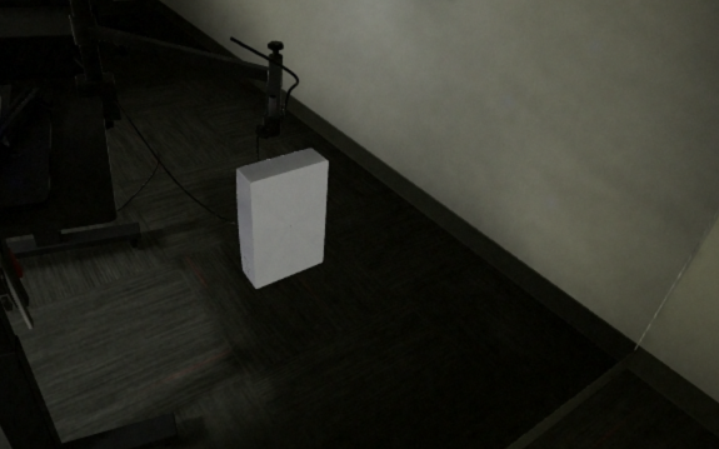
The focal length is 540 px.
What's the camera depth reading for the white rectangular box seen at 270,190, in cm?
44 cm

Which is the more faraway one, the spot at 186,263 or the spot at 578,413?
the spot at 186,263

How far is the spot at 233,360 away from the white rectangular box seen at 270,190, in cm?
133 cm

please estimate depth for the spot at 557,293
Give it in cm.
192 cm

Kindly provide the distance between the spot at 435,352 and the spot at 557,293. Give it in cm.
51 cm

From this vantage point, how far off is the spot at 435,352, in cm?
175 cm

